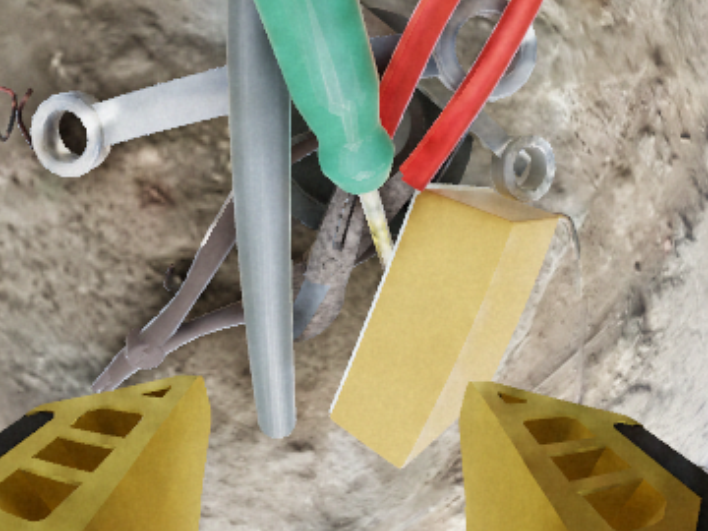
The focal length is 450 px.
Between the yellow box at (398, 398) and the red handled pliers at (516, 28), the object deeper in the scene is the yellow box.
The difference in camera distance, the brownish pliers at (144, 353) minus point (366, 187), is 5 cm.
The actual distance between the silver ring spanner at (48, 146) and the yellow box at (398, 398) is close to 22 cm.
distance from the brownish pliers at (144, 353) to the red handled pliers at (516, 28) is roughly 24 cm
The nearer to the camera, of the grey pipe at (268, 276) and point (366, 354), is the grey pipe at (268, 276).
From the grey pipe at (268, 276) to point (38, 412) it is 13 cm.
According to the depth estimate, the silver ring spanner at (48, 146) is 18 cm from the camera.
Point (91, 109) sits 18 cm from the camera.
